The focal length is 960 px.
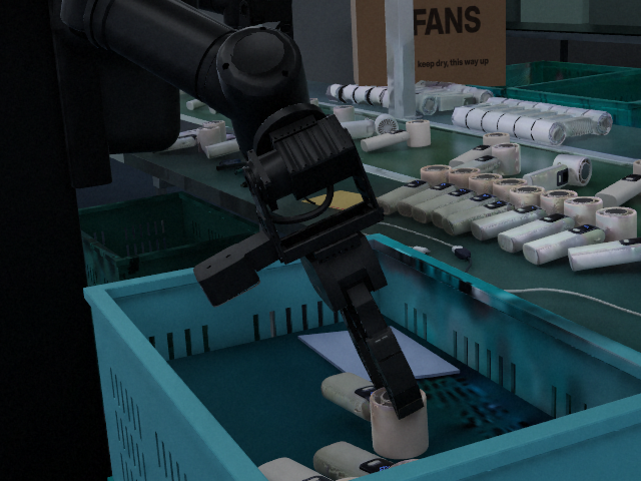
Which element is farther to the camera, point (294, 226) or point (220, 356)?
point (294, 226)

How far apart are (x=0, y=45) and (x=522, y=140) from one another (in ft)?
4.12

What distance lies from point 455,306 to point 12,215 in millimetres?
654

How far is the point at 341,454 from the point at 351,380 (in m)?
0.13

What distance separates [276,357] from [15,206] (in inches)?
17.97

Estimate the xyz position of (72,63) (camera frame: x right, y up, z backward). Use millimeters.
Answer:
(-353, 252, -1367)

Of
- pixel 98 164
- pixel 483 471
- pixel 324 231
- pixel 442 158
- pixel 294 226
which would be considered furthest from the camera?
pixel 442 158

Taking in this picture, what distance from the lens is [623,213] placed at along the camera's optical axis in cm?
133.0

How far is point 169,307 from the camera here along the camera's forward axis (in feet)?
4.05

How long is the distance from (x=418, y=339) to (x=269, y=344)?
0.20 metres

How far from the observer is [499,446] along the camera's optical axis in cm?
75.3

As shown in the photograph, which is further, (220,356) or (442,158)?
(442,158)

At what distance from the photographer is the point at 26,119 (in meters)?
1.37

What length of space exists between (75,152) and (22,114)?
9.0 centimetres

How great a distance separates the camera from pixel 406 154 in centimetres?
214.8

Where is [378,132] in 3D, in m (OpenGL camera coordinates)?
(0.140, 0.261, -2.330)

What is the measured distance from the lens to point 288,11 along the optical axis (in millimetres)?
1807

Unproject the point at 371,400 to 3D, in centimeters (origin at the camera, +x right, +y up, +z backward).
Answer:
(4.9, -15.5, -93.0)

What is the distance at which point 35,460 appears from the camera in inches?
58.45

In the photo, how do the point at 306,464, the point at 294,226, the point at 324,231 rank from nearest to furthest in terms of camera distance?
the point at 324,231 < the point at 306,464 < the point at 294,226

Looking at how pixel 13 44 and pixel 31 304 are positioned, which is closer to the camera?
pixel 13 44

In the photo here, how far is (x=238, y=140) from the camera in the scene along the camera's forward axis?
91.2cm

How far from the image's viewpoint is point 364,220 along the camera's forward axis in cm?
84.2
